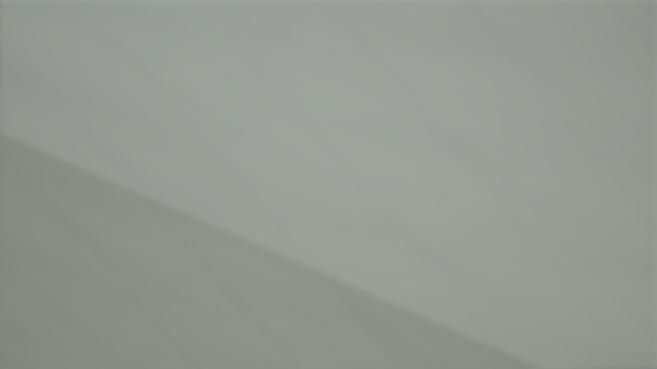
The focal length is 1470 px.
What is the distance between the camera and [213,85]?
27.4 cm

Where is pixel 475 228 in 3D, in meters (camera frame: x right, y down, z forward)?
(0.027, 0.008, 0.267)

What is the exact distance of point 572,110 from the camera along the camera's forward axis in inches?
9.79

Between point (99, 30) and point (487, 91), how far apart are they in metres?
0.076

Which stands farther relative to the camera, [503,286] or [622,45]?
[503,286]

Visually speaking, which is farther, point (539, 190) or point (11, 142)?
point (11, 142)

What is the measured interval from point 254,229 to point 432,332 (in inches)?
1.57

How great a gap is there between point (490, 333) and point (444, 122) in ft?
0.142

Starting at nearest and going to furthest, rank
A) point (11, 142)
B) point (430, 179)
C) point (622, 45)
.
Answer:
point (622, 45) < point (430, 179) < point (11, 142)

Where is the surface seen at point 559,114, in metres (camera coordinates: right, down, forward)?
(0.039, -0.012, 0.250)

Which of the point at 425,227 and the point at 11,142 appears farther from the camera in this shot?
the point at 11,142

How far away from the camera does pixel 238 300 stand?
29.5cm

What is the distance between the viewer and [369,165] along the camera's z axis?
0.269 m

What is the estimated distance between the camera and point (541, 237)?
0.860 ft

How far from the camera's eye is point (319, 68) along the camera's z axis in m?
0.264

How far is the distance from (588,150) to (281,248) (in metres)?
0.066

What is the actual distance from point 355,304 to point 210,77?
2.05 inches

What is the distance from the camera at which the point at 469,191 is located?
0.264 meters

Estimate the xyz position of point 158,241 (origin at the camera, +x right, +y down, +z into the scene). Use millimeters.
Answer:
(-34, 11, 296)

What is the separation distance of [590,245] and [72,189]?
0.106 meters

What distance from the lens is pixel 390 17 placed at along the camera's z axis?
10.00 inches

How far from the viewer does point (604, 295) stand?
262mm

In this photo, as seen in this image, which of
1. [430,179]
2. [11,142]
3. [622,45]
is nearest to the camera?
[622,45]
